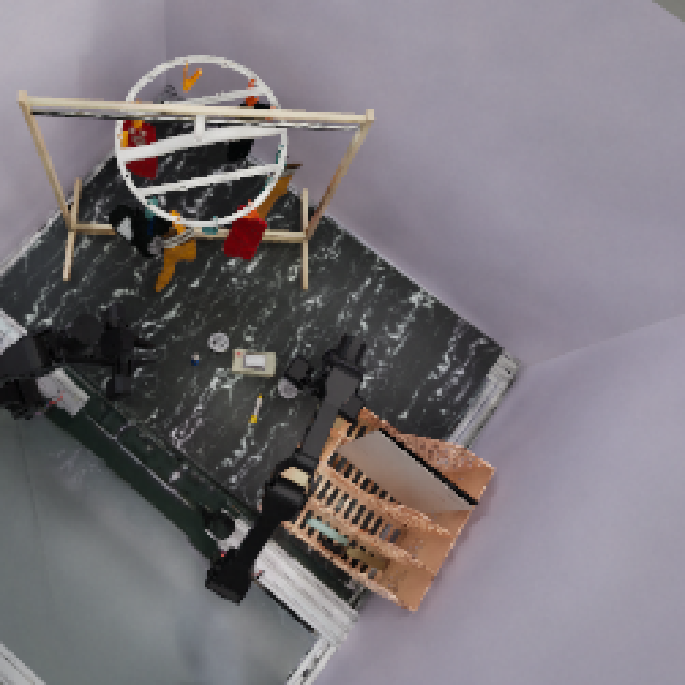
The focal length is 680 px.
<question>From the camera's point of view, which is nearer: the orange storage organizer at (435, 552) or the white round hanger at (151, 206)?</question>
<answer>the white round hanger</answer>
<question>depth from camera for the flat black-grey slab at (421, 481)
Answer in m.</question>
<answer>Close to 1.5 m.</answer>
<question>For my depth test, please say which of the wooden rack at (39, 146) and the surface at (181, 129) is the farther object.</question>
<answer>The surface at (181, 129), it's more distant.</answer>
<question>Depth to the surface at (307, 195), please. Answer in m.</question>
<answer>The camera is 1.8 m from the surface at (307, 195).</answer>
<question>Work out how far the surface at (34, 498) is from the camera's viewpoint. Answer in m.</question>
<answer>Estimated at 1.5 m.</answer>
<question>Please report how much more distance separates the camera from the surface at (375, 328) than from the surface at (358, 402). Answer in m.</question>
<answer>by 0.2 m</answer>
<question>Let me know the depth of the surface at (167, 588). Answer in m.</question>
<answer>It's roughly 1.5 m from the lens.</answer>
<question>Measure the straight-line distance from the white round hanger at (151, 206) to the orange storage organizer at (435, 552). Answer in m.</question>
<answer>Approximately 0.9 m.</answer>
